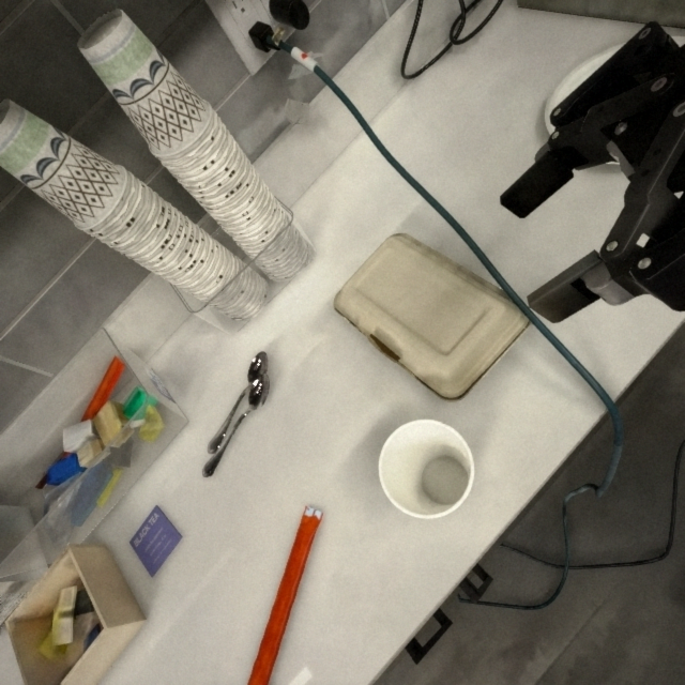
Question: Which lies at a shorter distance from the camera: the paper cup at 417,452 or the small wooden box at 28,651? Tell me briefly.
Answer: The paper cup is nearer the lens.

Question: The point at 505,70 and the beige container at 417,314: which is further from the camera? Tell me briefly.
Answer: My answer is the point at 505,70.

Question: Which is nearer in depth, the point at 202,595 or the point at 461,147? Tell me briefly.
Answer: Should be the point at 202,595.

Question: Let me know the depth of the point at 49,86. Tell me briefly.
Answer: Roughly 0.478 m from the viewpoint.

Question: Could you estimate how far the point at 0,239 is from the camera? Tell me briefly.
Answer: The point at 0,239 sits about 0.528 m away.

